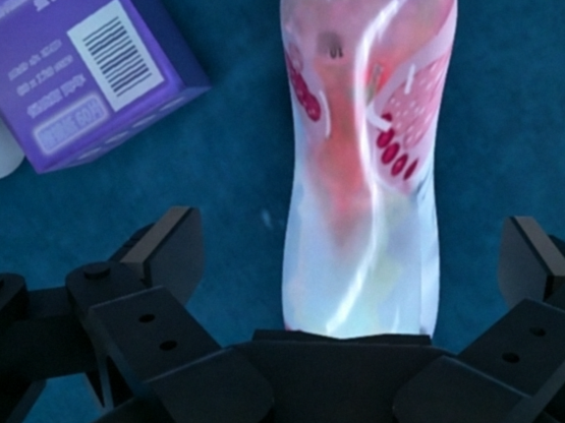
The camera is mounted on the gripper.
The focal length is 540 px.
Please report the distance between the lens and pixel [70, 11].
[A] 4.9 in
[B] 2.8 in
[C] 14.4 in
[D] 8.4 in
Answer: D
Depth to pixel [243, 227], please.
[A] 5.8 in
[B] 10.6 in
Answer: B
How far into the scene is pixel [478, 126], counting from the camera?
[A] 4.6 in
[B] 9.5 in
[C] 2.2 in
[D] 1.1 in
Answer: B
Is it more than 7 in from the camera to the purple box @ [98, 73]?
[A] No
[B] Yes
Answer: B
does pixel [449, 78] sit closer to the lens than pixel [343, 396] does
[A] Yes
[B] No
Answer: B
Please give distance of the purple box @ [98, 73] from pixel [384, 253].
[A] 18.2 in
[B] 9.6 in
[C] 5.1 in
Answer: C
